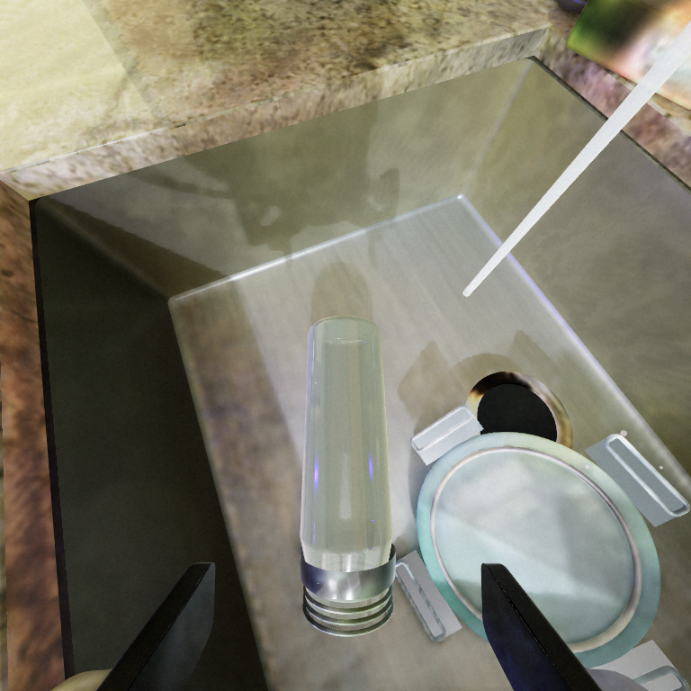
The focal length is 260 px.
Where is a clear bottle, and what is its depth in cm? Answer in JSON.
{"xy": [342, 524], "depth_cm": 16.4}
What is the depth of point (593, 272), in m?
0.234
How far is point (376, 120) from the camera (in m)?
0.208
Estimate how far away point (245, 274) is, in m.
0.299
